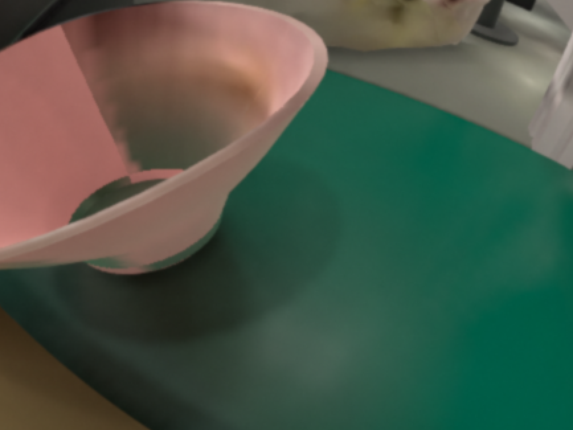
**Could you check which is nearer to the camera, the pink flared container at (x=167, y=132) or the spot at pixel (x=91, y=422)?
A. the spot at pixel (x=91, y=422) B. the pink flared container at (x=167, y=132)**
A

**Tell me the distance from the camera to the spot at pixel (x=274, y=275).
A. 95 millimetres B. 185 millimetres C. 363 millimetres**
B

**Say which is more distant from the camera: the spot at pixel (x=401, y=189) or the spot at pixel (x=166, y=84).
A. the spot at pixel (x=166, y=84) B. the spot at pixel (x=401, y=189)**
B

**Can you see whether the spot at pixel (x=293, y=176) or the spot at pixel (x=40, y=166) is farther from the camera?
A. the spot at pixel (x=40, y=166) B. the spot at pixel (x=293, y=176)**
B

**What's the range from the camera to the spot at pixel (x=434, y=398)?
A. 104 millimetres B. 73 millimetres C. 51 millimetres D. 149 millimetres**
D

